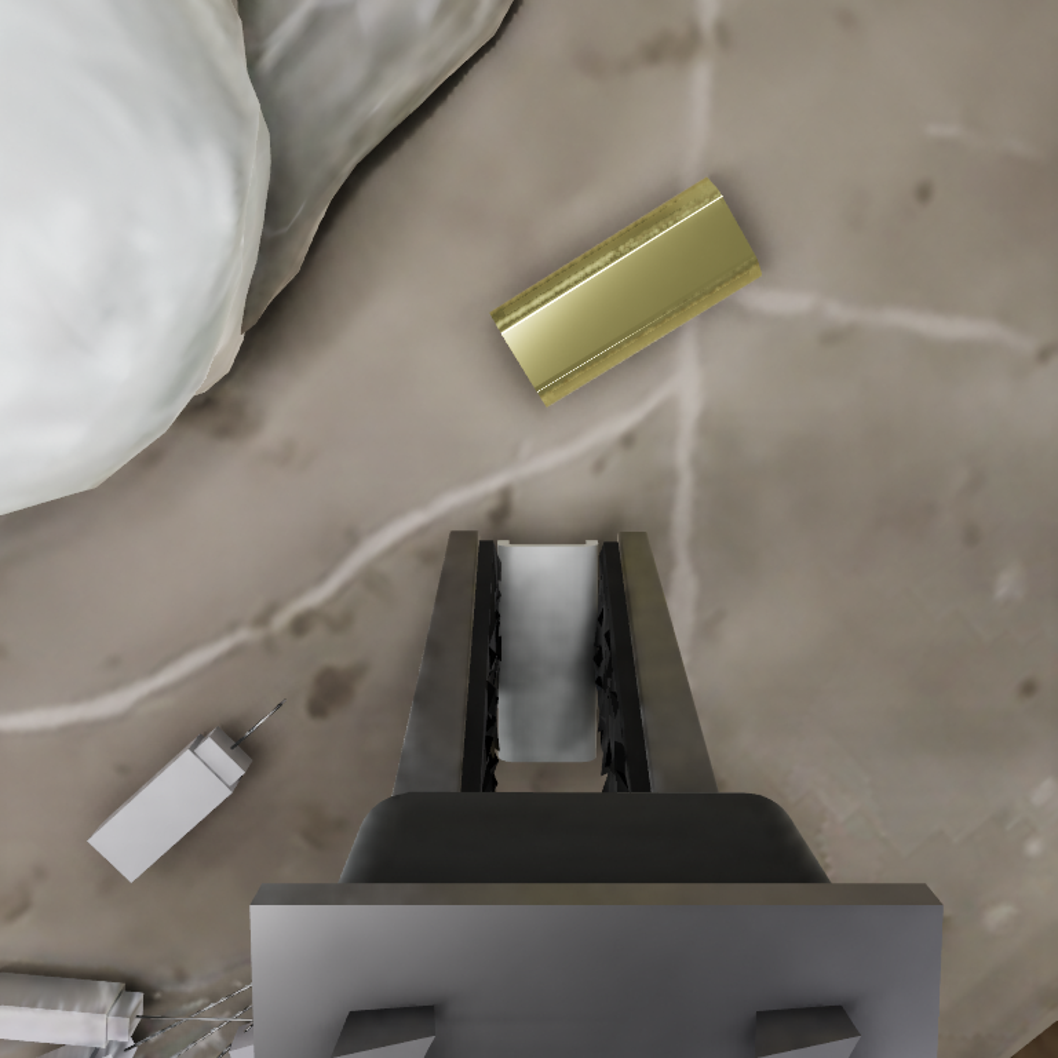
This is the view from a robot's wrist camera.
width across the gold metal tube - 1.6 centimetres
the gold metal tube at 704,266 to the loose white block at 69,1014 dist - 15.8 centimetres
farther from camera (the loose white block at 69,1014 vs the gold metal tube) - the loose white block
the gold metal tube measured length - 3.7 centimetres
